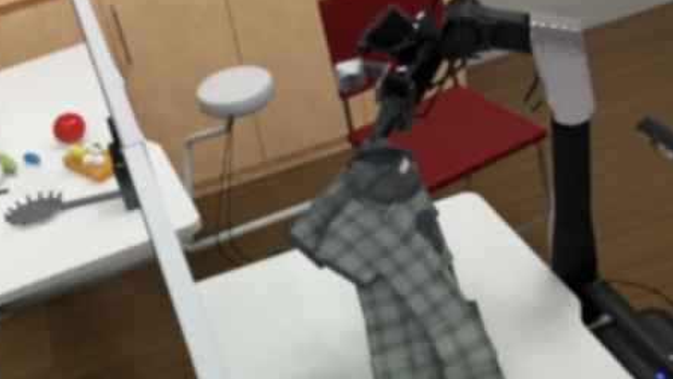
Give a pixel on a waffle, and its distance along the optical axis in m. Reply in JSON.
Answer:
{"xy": [97, 159], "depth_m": 2.175}

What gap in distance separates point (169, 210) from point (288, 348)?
557mm

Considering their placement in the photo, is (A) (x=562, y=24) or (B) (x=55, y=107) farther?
(B) (x=55, y=107)

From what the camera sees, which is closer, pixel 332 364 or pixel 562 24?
pixel 562 24

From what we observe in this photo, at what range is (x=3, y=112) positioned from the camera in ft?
8.557

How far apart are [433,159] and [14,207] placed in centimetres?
108.8

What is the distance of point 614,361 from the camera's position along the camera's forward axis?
146.2 centimetres

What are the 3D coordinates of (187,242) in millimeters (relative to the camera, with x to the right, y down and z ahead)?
(-509, 181, 3249)

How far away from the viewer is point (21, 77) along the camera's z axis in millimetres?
2794

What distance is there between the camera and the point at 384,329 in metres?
1.489

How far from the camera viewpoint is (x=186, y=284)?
1.892 feet

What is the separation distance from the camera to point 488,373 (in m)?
1.400

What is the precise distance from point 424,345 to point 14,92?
172.8cm

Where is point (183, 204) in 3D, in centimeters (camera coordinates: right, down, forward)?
(-32.9, 3.2, 203.9)

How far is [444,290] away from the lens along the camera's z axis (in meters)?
1.421

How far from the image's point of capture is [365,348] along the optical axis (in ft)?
5.149

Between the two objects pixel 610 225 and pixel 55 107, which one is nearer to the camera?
pixel 55 107

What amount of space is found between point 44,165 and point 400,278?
1.195 meters
